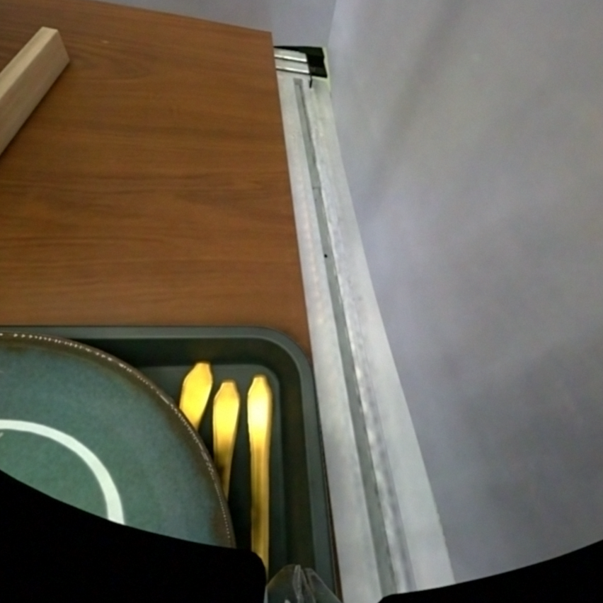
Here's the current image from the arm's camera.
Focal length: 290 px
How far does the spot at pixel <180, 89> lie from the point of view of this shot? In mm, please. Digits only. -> 292
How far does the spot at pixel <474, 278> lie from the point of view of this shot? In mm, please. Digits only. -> 142
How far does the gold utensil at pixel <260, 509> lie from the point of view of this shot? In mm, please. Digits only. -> 129
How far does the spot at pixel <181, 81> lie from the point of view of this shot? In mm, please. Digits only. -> 300
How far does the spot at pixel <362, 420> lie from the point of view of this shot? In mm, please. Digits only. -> 186
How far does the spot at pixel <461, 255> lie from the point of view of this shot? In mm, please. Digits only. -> 150
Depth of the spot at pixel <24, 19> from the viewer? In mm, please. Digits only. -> 306
